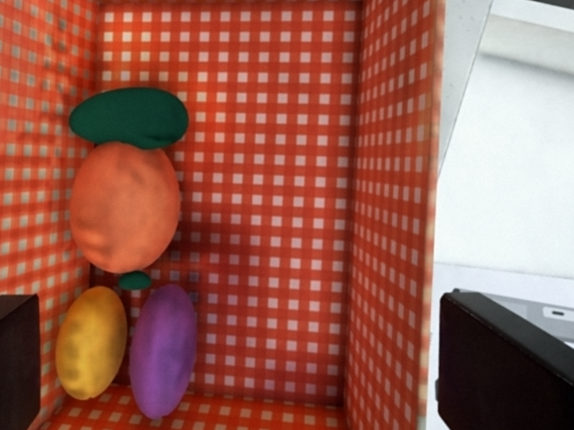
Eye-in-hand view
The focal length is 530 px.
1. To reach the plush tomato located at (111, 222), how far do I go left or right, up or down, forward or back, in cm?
Move 5.7 cm to the left, 0.3 cm up and 13.7 cm forward.
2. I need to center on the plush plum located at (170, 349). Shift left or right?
My answer: left.
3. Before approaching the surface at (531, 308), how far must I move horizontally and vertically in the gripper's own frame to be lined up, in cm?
To center the surface at (531, 308) on the tool axis, the gripper moves 22.8 cm to the right and 8.8 cm down.
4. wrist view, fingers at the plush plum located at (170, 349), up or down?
The answer is down.
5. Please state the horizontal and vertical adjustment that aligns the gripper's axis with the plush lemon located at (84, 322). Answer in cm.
Aligning the claw with the plush lemon located at (84, 322) in the gripper's own frame takes 7.2 cm to the left and 4.6 cm down.
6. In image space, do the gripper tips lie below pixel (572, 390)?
No.
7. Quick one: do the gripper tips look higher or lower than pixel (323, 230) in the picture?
In the picture, the gripper tips appear lower than pixel (323, 230).
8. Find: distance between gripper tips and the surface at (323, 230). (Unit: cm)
Close to 17.9 cm.
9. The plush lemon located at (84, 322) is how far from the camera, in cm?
24.7 cm or so.
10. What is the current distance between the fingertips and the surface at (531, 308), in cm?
Something like 39.3 cm.
